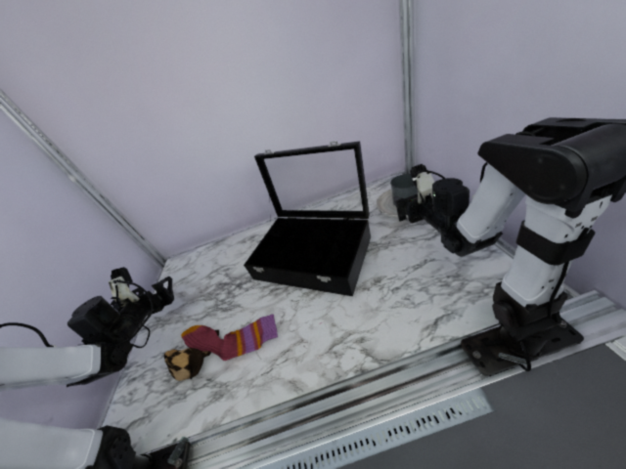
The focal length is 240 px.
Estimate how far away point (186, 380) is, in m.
0.623
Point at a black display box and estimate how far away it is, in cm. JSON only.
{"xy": [300, 174], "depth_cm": 79.5}
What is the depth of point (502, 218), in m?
0.404
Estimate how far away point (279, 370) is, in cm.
57.5
